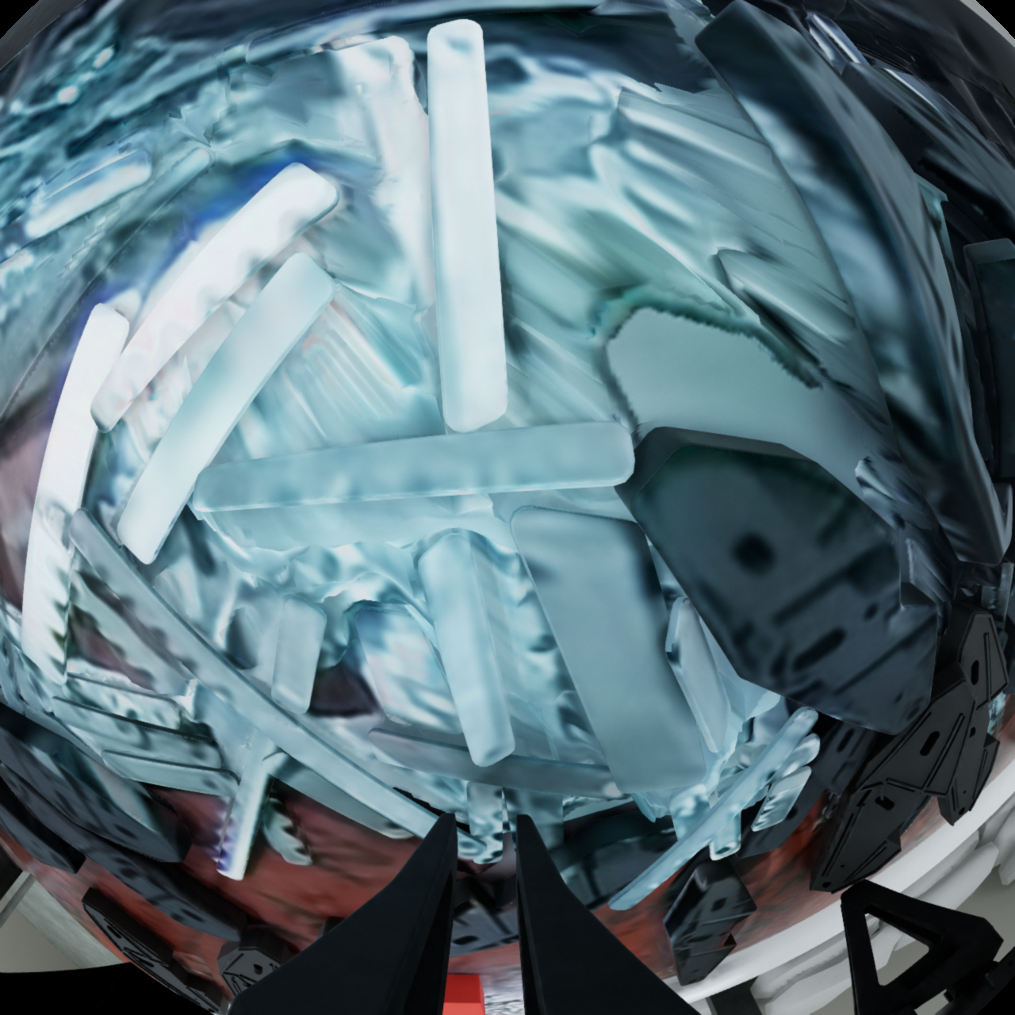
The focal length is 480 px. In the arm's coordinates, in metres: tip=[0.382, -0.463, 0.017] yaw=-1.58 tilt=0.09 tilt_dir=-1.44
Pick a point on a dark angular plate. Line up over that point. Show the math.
Dark angular plate: pixel (704, 940)
Where the gripper would land: (484, 801)
Gap right in the picture ≈ 0.094 m
Gap up in the picture ≈ -0.115 m
Picture right, in the arm's axes = (cos(yaw), sin(yaw)) = (cos(-1.58), sin(-1.58)) = (-0.009, -1.000)
Picture up, in the arm's axes = (-sin(yaw), cos(yaw)) = (1.000, -0.009)
Move = gap right × picture right + gap up × picture up = 0.094 × (-0.009, -1.000) + (-0.115) × (1.000, -0.009) = (-0.116, -0.093) m
Goal = tip + move = (0.382, -0.463) + (-0.116, -0.093) = (0.266, -0.556) m
Distance to move = √((-0.116)² + (-0.093)²) = 0.149 m
Already lined up (within 0.02 m)? 0.149 ≥ 0.02, so no
